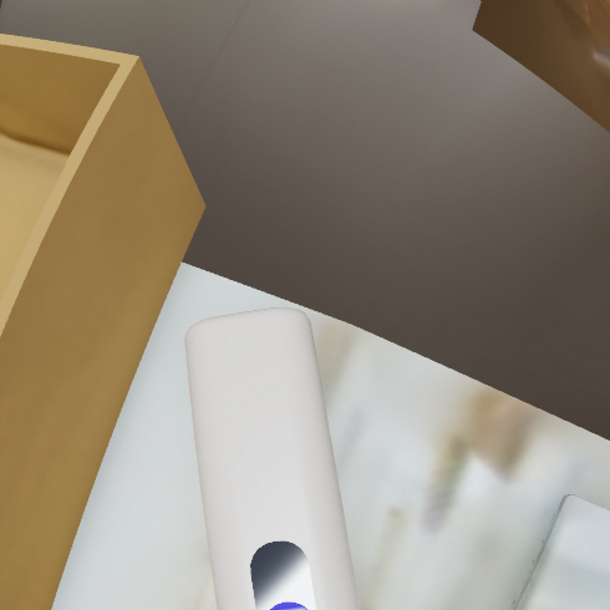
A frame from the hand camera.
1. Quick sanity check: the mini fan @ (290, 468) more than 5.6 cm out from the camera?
Yes
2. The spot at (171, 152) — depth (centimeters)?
17.2
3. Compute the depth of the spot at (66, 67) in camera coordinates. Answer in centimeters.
14.5
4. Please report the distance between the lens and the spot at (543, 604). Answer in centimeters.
16.9
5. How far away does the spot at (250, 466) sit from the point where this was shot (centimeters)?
13.3
